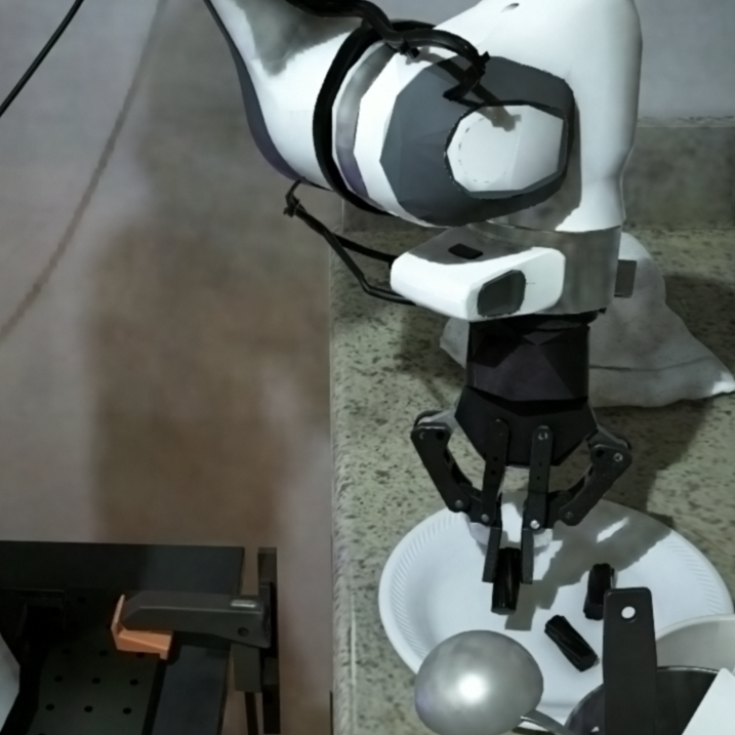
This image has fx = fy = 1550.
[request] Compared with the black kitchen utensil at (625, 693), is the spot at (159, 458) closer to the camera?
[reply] no
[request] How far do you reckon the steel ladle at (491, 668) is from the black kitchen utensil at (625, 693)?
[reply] around 0.067 m
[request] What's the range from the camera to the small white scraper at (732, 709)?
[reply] around 0.681 m
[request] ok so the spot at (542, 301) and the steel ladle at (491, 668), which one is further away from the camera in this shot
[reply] the spot at (542, 301)
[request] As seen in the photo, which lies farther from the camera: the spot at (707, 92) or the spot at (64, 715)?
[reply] the spot at (707, 92)
